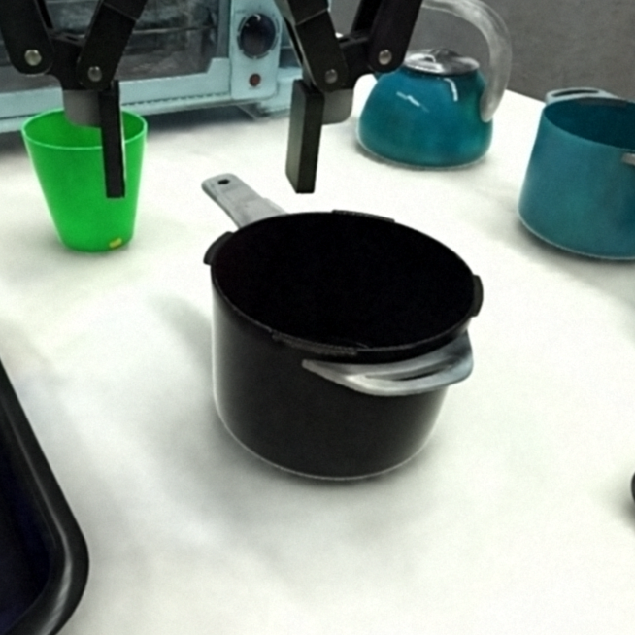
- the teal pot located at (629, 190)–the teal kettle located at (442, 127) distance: 18.0 cm
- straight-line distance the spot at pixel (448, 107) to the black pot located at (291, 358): 40.2 cm
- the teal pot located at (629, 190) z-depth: 45.4 cm
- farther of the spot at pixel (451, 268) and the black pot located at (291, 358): The spot at pixel (451, 268)
